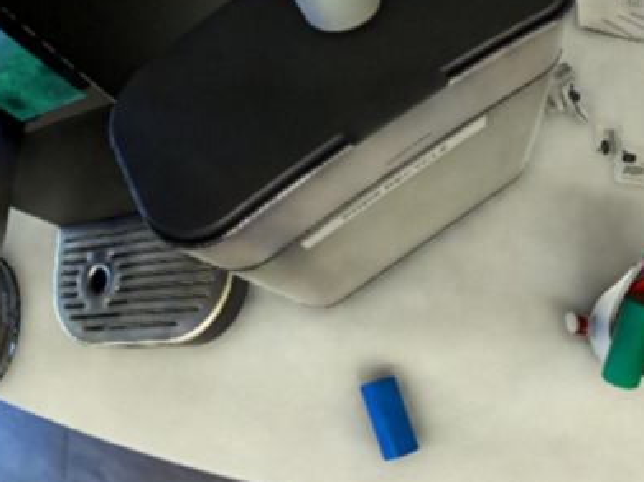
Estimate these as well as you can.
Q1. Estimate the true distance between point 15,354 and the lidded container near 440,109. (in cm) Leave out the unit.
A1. 53.1

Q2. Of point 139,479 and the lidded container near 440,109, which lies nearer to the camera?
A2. lidded container near 440,109

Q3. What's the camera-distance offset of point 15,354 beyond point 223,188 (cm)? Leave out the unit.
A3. 28.5

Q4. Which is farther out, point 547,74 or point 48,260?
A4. point 48,260

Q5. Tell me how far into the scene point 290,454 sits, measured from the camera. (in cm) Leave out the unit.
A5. 38.9

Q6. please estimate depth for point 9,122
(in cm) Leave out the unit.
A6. 26.7

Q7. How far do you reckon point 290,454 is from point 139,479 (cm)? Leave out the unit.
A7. 120.7

